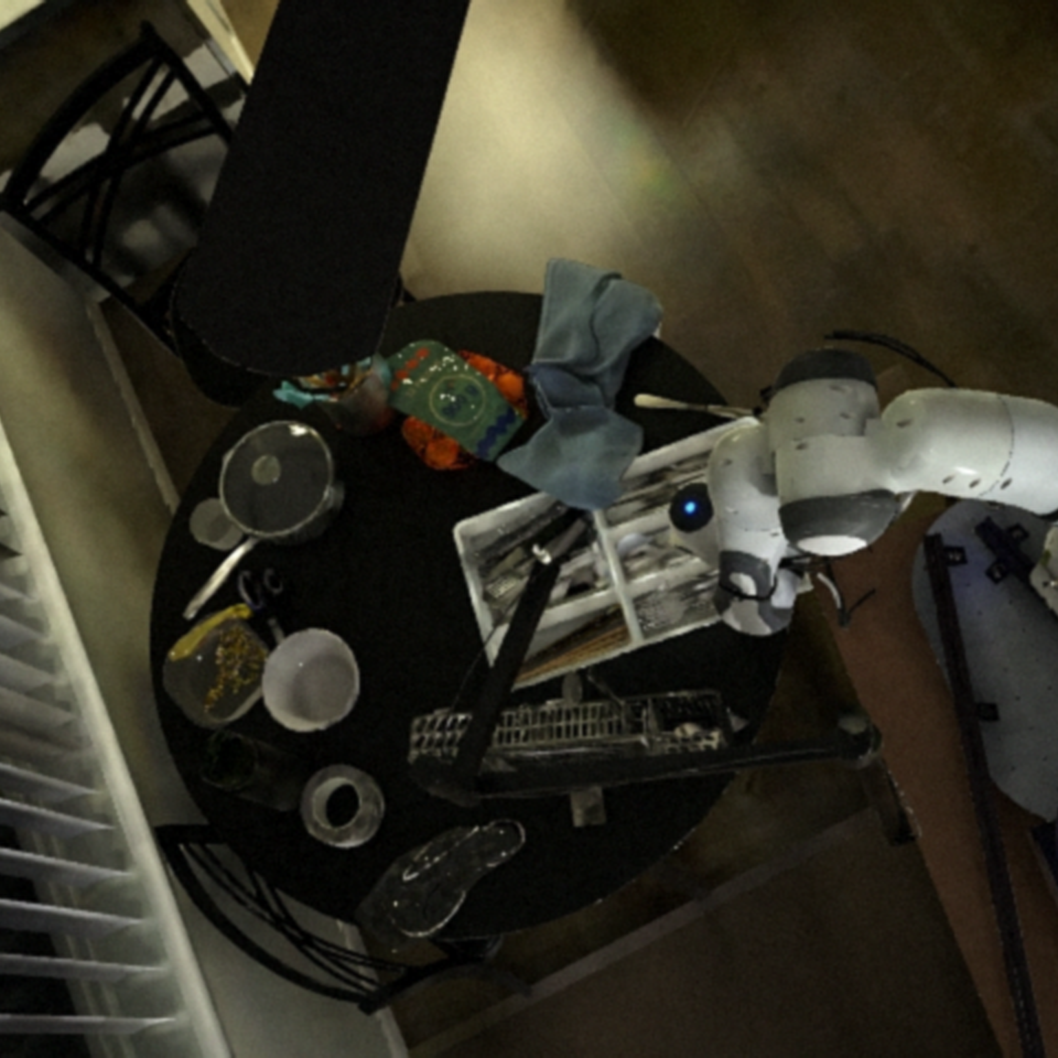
Operator: Is the width of the clear plastic container at pixel <201, 684> above 0.08 metres? Write 1 for yes and 0 for no.
Robot: 1
Operator: What's the depth to the clear plastic container at pixel <201, 684>? Tell me briefly.
Robot: 2.58 metres, roughly.
Operator: So how far away from us is the ceiling fan blades in this picture? Answer in a sentence.
Robot: The depth is 1.10 metres.
